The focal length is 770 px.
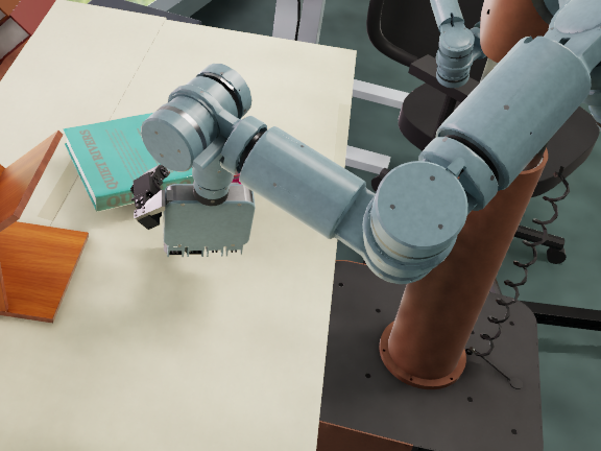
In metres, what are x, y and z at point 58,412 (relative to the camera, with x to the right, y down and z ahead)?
(-0.283, 0.219, 0.903)

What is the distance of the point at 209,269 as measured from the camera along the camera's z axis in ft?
3.605

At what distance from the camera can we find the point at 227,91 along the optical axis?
768 mm

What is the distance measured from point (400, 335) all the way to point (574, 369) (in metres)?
0.742

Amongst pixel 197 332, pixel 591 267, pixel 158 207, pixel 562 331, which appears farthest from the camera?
pixel 591 267

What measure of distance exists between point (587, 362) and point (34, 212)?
159.1cm

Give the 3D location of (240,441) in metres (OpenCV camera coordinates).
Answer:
(-0.070, 0.253, 0.908)

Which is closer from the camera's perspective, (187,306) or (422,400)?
(187,306)

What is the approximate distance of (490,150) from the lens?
25.97 inches

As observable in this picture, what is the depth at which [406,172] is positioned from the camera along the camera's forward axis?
2.045 feet

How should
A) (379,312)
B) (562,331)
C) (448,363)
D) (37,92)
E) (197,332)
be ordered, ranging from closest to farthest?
(197,332) < (37,92) < (448,363) < (379,312) < (562,331)

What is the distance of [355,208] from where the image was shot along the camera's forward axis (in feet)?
2.414

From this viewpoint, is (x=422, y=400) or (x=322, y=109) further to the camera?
(x=422, y=400)

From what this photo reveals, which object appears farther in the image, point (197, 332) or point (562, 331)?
point (562, 331)

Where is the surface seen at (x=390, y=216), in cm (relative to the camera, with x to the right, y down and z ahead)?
(7.1, -0.7, 61.3)

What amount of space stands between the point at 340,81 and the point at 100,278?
0.664 meters

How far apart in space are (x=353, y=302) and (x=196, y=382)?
0.870 m

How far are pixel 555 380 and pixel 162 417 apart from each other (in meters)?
1.440

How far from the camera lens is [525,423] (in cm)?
161.0

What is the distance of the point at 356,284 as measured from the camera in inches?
72.19

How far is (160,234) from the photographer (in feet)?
3.731

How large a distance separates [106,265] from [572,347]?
1.520 meters

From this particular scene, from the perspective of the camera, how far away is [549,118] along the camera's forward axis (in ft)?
2.227
